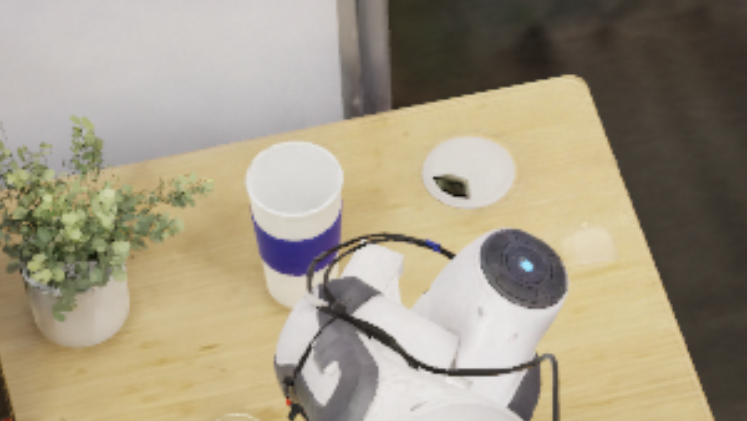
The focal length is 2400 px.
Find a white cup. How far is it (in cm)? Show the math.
Location: (300, 175)
Endpoints: (254, 225), (340, 225)
Apparent size = 340 - 254 = 86 px
Actual size: about 7.9 cm
Depth = focal length * actual size / apparent size = 2400 * 7.9 / 86 = 220.5 cm
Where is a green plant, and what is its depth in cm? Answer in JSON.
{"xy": [73, 282], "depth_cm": 219.8}
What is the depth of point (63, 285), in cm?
219.9
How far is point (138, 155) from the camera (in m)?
2.503
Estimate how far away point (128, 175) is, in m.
2.423
